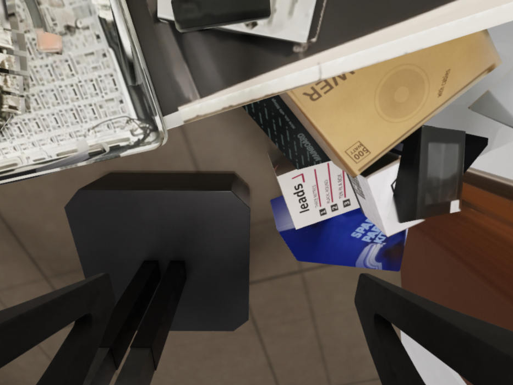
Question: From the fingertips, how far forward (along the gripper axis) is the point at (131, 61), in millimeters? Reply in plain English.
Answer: Depth-wise, along the approach, the point at (131, 61) lies in front of the fingers by 174 millimeters.

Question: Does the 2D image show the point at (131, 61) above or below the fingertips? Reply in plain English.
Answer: The point at (131, 61) appears above the fingertips in the 2D image.

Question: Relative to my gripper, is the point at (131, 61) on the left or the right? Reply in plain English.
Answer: With the gripper as reference, the point at (131, 61) sits to the left.

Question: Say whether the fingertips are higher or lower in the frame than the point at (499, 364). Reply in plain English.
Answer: The fingertips are higher in the frame.

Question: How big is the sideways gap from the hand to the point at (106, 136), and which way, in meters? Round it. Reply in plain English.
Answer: Centering the tool tip on the point at (106, 136) calls for a sideways translation of 0.13 meters left.

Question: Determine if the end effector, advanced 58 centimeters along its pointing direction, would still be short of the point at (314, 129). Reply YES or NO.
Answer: NO

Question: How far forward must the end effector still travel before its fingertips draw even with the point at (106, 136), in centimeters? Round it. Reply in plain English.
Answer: Looking down the gripper's axis, the fingertips are behind the point at (106, 136) by 18 centimeters.

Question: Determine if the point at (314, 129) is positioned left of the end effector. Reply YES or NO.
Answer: NO

